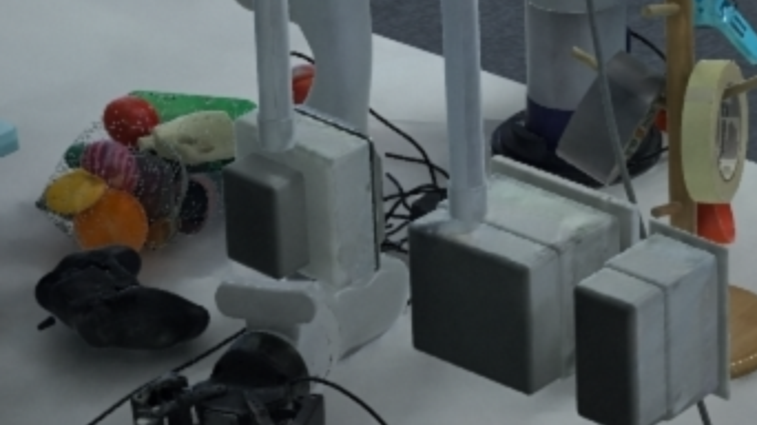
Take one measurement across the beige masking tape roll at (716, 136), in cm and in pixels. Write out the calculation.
Physical size ~ 11.7 cm
Edge pixels: (714, 59), (714, 203)
Size in pixels = 203 - 59 = 144 px
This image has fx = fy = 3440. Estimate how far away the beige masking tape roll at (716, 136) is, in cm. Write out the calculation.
Distance = focal length * physical size / size in pixels = 3440 * 11.7 / 144 = 279.5 cm
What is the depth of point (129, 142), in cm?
312.3
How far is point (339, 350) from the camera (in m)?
2.839
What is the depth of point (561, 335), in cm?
227.8
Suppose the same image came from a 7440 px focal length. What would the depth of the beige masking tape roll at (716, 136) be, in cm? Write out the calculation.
Distance = focal length * physical size / size in pixels = 7440 * 11.7 / 144 = 604.5 cm
